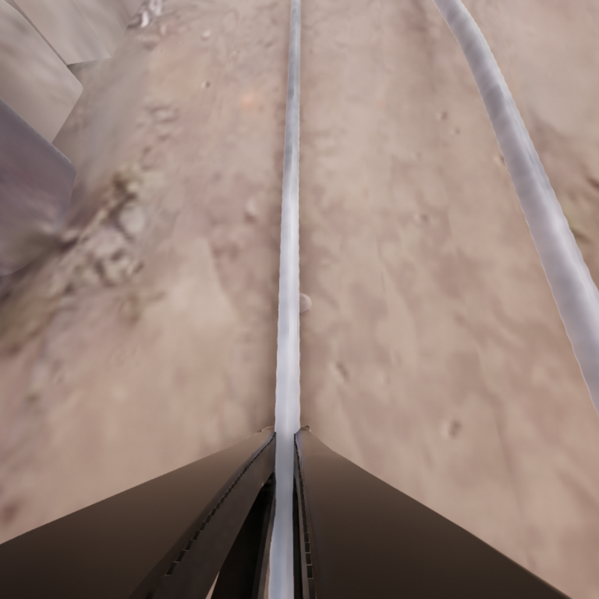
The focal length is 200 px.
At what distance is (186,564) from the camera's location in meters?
0.017

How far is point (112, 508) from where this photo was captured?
0.022 m

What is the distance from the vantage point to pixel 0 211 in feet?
0.360

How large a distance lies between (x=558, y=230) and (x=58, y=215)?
0.250 metres

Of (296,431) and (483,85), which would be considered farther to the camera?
(483,85)

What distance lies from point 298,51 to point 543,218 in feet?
0.612

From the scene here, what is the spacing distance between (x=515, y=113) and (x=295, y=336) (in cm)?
12.7

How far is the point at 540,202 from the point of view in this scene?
7.0 cm

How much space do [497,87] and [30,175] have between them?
0.813 ft

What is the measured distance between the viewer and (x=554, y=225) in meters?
0.066

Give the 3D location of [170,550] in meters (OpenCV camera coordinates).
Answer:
(-0.011, 0.021, 0.017)

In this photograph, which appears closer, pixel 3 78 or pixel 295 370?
pixel 295 370

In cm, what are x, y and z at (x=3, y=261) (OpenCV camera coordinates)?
(-17.2, -2.2, 11.8)

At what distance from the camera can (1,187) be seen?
0.354 ft

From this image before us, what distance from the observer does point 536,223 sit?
0.228 feet

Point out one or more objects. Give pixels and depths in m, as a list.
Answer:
- single long rebar (285, 563): 0.053 m

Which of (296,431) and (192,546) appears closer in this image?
(192,546)

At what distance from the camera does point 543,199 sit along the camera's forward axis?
0.228ft
